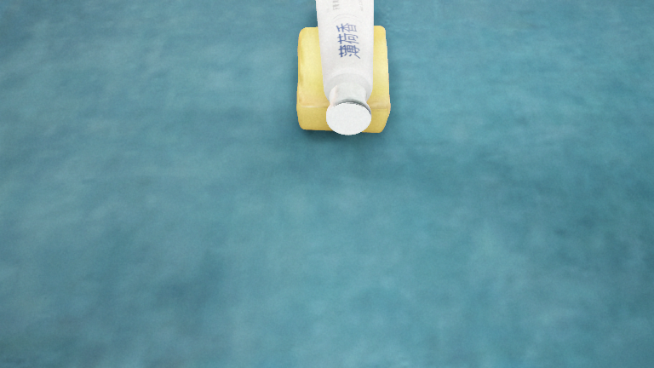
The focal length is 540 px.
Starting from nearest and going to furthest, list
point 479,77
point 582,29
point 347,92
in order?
point 347,92, point 479,77, point 582,29

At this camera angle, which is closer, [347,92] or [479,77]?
[347,92]

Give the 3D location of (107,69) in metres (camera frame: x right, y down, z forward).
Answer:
(-0.182, -0.095, 0.452)

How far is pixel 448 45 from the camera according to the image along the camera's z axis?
0.469 metres

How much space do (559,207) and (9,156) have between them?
0.388m

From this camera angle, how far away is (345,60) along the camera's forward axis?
372mm

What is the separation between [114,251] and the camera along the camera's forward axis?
13.57 inches

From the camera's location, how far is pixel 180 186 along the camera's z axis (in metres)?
0.377

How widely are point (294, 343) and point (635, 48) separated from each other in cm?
38.5

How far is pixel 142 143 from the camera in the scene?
0.401 m

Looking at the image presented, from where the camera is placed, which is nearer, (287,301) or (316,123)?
(287,301)

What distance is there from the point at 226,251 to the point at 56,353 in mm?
109

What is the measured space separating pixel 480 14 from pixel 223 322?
14.07 inches

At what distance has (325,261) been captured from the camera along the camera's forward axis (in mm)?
340

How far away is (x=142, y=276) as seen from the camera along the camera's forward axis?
334 mm

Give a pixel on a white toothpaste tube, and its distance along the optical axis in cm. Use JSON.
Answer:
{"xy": [335, 34], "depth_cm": 39.9}

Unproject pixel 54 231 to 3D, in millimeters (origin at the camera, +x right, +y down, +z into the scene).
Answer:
(-177, 31, 354)

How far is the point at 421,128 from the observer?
0.409 meters
